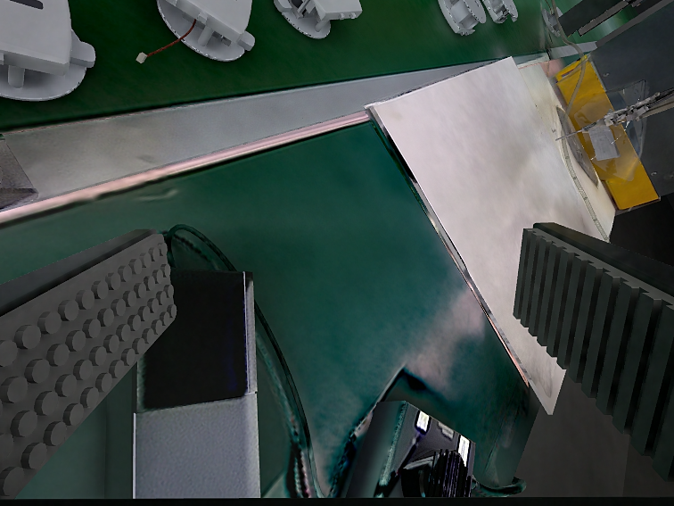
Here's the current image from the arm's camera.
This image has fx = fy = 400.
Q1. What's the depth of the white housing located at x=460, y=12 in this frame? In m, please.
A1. 0.602 m

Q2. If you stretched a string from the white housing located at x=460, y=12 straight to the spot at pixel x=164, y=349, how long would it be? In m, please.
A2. 0.652 m

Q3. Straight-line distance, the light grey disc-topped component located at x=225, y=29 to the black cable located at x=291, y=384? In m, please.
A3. 0.230 m

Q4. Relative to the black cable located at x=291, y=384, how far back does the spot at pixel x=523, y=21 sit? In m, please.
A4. 0.652 m

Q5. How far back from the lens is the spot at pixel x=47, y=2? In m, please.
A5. 0.187 m

